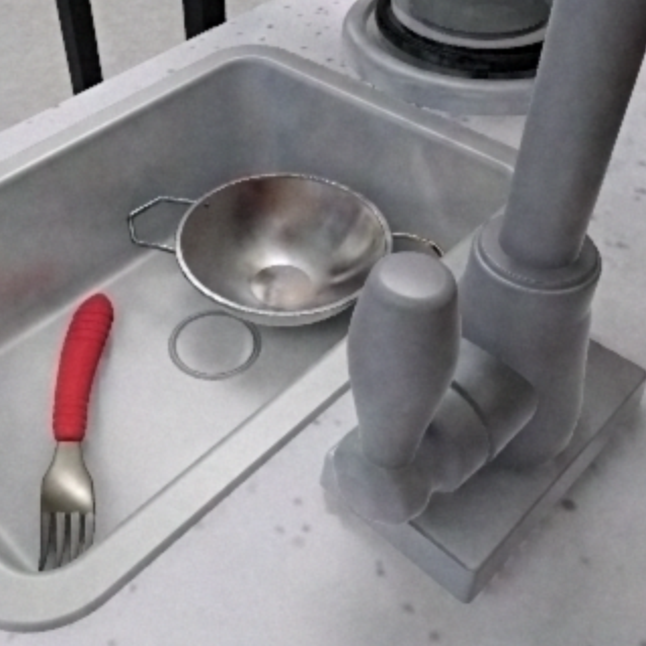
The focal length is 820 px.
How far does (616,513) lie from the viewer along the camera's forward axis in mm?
241

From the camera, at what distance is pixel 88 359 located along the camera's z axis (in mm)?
341

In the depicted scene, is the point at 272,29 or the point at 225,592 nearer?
the point at 225,592

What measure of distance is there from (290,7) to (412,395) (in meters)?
0.342

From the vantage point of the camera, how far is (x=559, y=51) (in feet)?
0.521

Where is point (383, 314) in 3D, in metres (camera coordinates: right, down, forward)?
(0.010, -0.002, 0.153)

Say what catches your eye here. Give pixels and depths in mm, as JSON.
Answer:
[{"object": "fork", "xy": [82, 359], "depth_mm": 340}, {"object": "tap lever", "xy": [391, 308], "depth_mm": 151}, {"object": "silver metal pot", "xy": [262, 262], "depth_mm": 396}]

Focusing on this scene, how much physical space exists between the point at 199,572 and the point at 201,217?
0.658 ft

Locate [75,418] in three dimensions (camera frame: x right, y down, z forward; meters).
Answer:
(-0.098, 0.037, 0.317)

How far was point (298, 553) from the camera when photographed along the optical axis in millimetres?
226

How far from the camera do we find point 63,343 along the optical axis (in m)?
0.349

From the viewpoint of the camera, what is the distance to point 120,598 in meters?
0.214

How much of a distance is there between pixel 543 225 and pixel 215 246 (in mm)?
226

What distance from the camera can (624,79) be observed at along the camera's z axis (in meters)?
0.160

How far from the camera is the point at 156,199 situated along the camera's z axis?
383 mm

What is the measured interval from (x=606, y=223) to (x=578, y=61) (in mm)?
177
